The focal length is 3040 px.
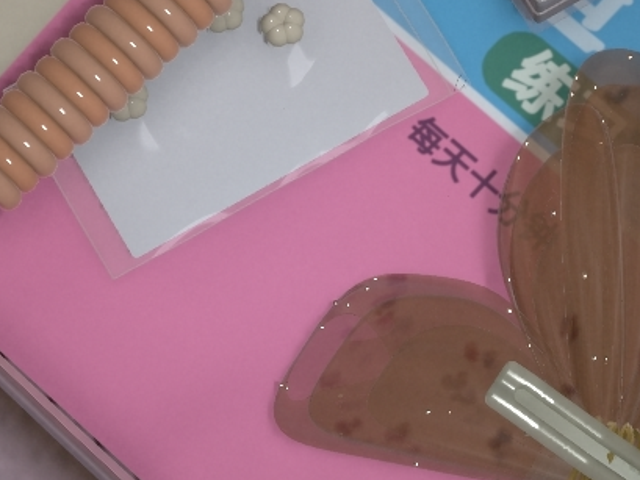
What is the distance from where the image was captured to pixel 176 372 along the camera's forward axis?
1.834 ft

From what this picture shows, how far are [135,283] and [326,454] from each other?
0.157 feet

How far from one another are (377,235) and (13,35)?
0.262ft

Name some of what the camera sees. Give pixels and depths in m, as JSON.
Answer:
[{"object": "orange ribbed hair clip", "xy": [121, 63], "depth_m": 0.554}]

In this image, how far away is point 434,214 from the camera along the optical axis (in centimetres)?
56.6

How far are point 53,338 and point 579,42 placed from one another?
0.373 ft

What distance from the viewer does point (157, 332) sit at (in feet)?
1.841

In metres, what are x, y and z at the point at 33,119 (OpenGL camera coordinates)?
(-0.052, 0.022, -0.551)

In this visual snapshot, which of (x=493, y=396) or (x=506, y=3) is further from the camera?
(x=506, y=3)

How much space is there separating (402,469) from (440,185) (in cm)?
5.5

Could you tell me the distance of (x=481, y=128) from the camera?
1.873 ft

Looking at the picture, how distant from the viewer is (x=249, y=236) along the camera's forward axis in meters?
0.566

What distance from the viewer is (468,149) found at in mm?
570

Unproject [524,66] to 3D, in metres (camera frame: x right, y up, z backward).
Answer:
(0.039, 0.033, -0.574)

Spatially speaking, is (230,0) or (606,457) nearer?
(606,457)

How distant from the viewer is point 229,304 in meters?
0.562

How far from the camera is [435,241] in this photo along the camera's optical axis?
56.5cm
